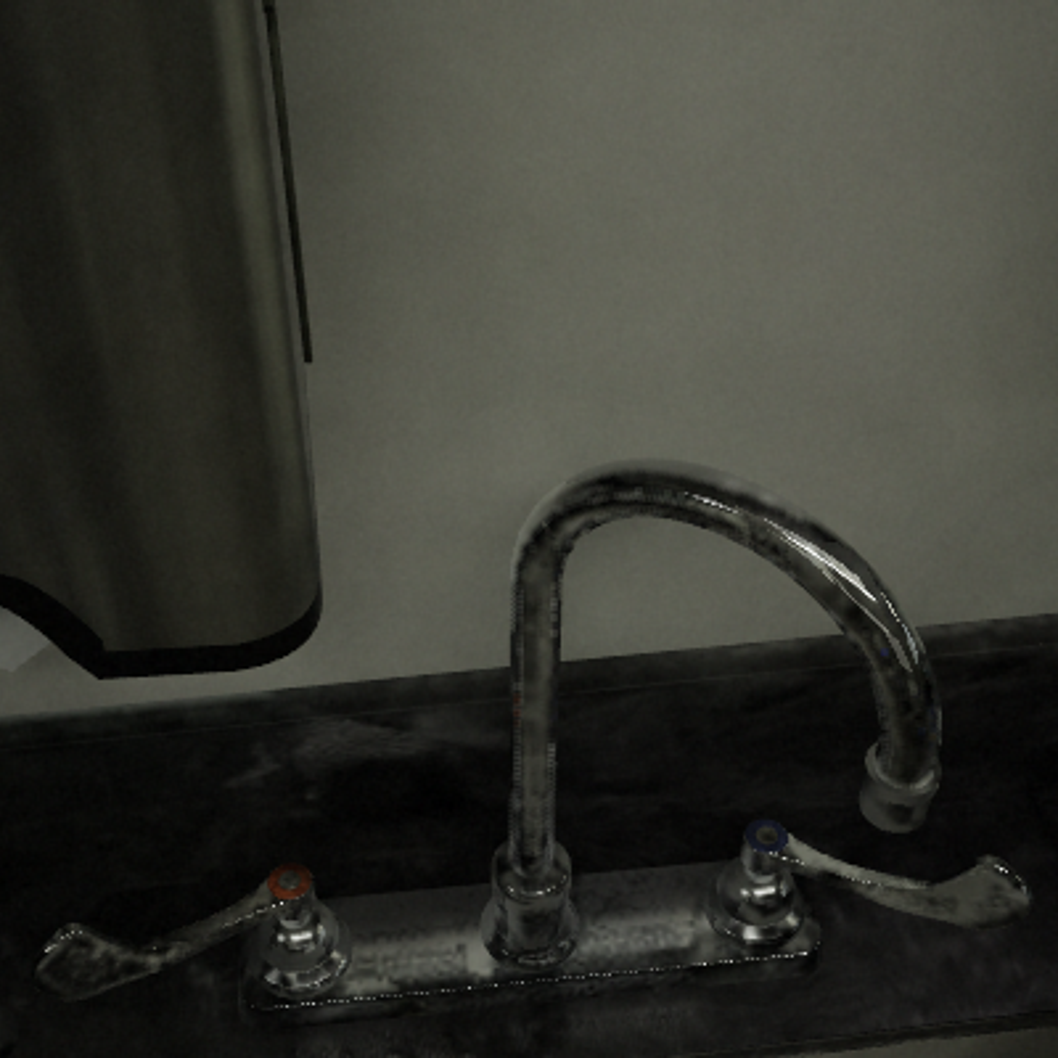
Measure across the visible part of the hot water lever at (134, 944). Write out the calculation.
Real size ≈ 11.6 cm
Edge pixels: (32, 973), (314, 895)
Apparent size = √((314 − 32)² + (973 − 895)²) = 293 px
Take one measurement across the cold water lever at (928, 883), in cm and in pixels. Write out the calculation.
Real size ≈ 11.8 cm
Edge pixels: (741, 853), (1031, 900)
Apparent size = √((1031 − 741)² + (900 − 853)²) = 294 px
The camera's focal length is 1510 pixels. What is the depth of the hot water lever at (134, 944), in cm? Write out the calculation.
Depth = focal length × real size ÷ apparent size = 1510 × 11.6 ÷ 293 = 59.8 cm
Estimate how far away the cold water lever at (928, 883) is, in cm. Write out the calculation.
Depth = focal length × real size ÷ apparent size = 1510 × 11.8 ÷ 294 = 60.6 cm
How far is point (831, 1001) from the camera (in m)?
0.655
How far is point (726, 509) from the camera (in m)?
0.444
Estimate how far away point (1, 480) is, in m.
0.307
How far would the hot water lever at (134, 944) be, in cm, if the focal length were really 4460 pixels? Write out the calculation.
Depth = focal length × real size ÷ apparent size = 4460 × 11.6 ÷ 293 = 176.6 cm
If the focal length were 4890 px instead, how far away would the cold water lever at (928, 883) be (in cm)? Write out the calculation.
Depth = focal length × real size ÷ apparent size = 4890 × 11.8 ÷ 294 = 196.3 cm
